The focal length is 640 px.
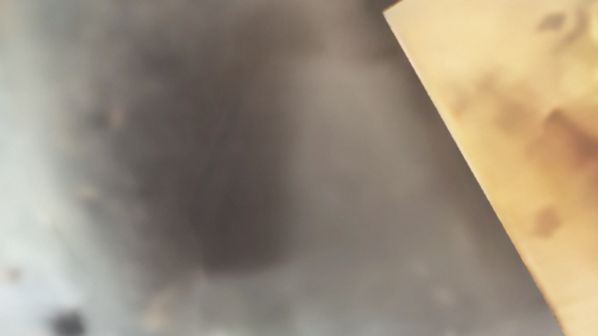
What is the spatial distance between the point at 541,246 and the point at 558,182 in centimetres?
3.0

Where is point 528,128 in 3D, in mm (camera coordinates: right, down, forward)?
(91, -16, 256)

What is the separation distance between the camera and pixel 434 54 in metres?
0.244

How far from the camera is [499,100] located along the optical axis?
251 mm

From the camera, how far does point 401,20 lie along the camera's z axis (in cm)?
24.0

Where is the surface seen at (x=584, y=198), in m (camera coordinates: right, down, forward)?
(0.118, 0.013, 0.267)

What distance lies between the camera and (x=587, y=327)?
0.290 m

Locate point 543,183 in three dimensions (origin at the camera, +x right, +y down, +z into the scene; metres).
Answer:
(0.100, 0.006, 0.264)

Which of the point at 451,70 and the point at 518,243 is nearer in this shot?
the point at 451,70

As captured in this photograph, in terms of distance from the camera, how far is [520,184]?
264 millimetres

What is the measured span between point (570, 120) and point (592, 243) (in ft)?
0.188

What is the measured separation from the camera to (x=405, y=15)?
23.9 cm

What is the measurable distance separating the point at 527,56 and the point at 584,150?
0.155ft

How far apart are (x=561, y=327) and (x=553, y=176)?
7.5 cm

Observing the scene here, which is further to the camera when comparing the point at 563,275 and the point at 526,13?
the point at 563,275

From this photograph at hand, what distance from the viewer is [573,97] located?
0.251m

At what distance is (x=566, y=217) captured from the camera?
0.270 m

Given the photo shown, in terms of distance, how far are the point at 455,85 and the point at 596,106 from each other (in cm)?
5.6

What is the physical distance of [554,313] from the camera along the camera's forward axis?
0.287 m

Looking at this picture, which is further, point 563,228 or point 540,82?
point 563,228
